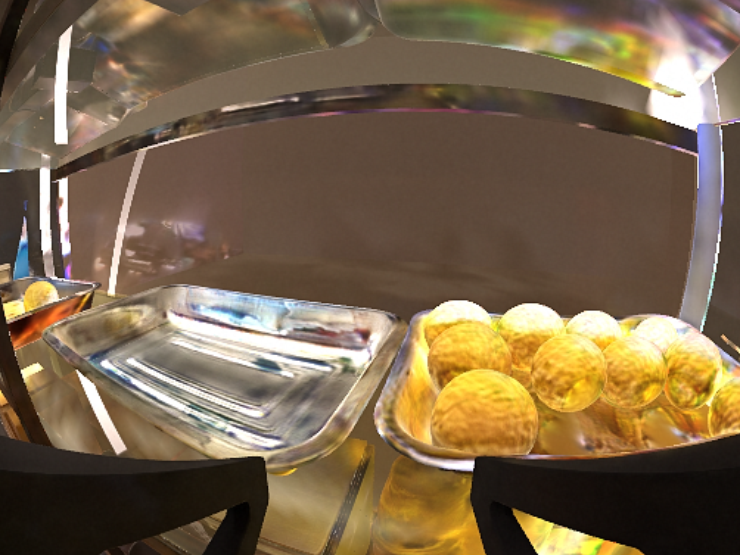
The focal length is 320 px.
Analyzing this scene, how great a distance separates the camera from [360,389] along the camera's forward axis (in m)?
0.154

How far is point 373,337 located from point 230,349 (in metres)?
0.133

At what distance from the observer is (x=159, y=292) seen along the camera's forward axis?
1.068ft

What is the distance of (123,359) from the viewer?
229mm

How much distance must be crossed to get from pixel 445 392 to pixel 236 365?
0.179 metres

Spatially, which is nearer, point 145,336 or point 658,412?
point 658,412

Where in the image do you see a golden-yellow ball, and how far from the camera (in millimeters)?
(501, 426), 116 millimeters

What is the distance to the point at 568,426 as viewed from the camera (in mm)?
163

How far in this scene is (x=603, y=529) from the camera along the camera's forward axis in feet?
0.078

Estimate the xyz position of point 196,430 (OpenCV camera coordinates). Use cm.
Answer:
(-7.3, 6.5, 11.2)

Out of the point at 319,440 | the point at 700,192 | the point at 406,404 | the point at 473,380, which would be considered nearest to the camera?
the point at 319,440

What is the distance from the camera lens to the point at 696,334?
145 mm

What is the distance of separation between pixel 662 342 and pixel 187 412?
36.4 centimetres

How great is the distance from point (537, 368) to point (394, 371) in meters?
0.092

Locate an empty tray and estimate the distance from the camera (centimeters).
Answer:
[167, 346], 26.6 centimeters

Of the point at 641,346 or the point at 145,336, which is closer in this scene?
the point at 641,346

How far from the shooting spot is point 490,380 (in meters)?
0.136

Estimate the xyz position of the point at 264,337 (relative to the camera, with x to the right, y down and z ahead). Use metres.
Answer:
(-0.100, 0.057, 0.289)

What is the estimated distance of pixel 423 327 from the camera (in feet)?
0.825
